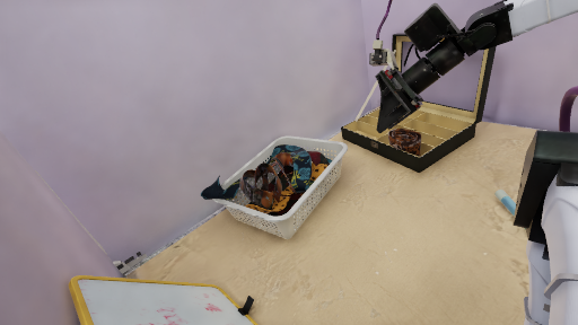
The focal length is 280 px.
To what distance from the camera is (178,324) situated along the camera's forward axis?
0.43 metres

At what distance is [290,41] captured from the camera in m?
0.91

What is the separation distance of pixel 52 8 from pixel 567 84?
4.063ft

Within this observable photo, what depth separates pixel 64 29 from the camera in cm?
56.5

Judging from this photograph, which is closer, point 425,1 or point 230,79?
point 230,79

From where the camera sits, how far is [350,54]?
1096 mm

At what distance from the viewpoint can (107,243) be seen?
0.73 m

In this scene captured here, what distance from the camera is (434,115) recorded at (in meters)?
0.97

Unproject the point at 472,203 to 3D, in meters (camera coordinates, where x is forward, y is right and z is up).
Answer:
(0.669, 0.432, -0.097)

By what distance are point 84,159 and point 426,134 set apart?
92.2cm

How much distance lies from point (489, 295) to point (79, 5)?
37.15 inches

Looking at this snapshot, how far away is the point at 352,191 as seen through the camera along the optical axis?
2.641 feet

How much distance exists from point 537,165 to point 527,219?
7.5 centimetres

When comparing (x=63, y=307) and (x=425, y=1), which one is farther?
(x=425, y=1)

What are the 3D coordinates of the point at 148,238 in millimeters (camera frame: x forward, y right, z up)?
(792, -392, -212)

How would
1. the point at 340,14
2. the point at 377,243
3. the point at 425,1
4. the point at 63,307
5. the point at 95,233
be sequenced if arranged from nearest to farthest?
1. the point at 63,307
2. the point at 377,243
3. the point at 95,233
4. the point at 425,1
5. the point at 340,14

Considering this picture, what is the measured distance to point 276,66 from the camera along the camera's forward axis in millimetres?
898
